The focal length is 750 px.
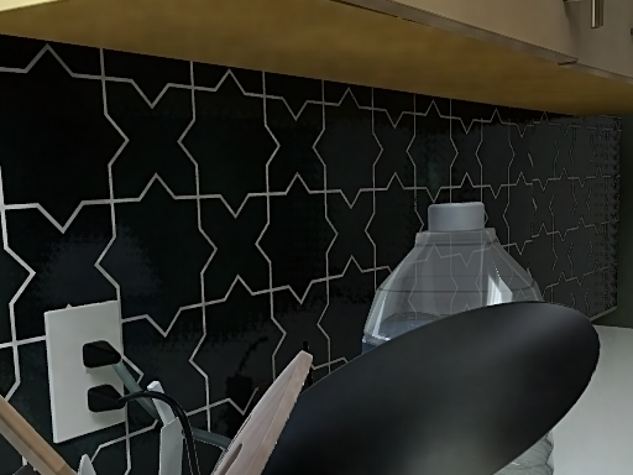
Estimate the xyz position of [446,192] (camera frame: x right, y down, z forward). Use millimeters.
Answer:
(200, -69, 1169)

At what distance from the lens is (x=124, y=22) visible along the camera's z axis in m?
0.526

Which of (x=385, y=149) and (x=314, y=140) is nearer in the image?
(x=314, y=140)

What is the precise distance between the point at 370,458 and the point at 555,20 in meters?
0.518

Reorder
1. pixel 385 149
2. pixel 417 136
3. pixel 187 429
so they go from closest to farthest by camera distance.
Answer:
pixel 187 429 < pixel 385 149 < pixel 417 136

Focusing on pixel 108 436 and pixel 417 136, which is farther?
pixel 417 136

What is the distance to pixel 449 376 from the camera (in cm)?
25.0

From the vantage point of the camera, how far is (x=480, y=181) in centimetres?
125.8

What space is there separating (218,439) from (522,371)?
0.383 m

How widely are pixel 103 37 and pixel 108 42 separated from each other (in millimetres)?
28

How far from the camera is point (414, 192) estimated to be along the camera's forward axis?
3.587 ft

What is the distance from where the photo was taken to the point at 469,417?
0.807ft

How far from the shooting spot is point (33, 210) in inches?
24.01

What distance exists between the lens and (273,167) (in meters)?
0.847

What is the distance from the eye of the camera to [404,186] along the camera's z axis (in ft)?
3.514

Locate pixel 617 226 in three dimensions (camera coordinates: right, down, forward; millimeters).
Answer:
(723, -23, 1847)

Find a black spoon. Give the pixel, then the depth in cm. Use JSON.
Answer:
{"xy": [500, 391], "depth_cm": 24.4}

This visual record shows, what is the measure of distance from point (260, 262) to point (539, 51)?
1.179ft
